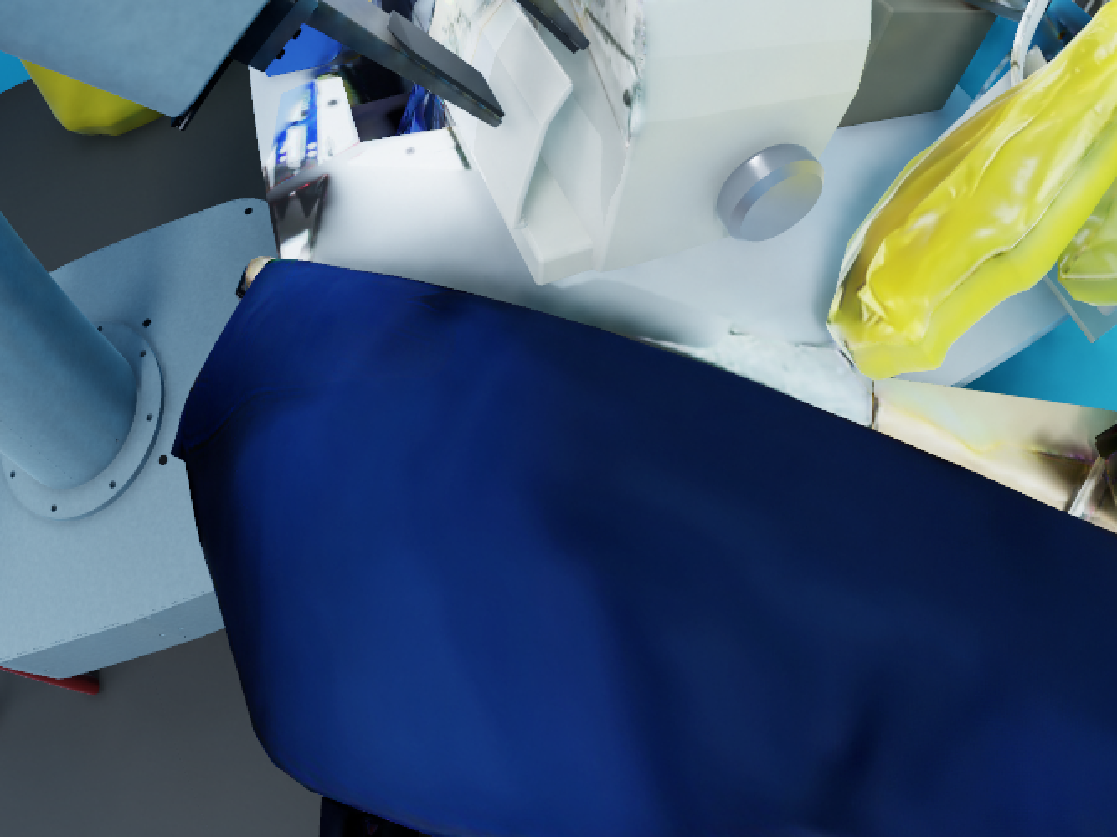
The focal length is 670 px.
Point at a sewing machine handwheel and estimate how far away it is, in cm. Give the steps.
Pixel: (757, 189)
Endpoints: (725, 226), (815, 158)
Apparent span = √((815 - 725)² + (226 - 158)²) = 113 px
True span ≈ 4.9 cm
Distance = focal length × true span / apparent span = 670 × 4.9 / 113 = 29.1 cm
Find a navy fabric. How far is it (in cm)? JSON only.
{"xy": [504, 569], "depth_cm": 17.7}
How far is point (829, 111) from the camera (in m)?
0.28
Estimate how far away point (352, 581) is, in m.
0.17
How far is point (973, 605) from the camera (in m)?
0.21
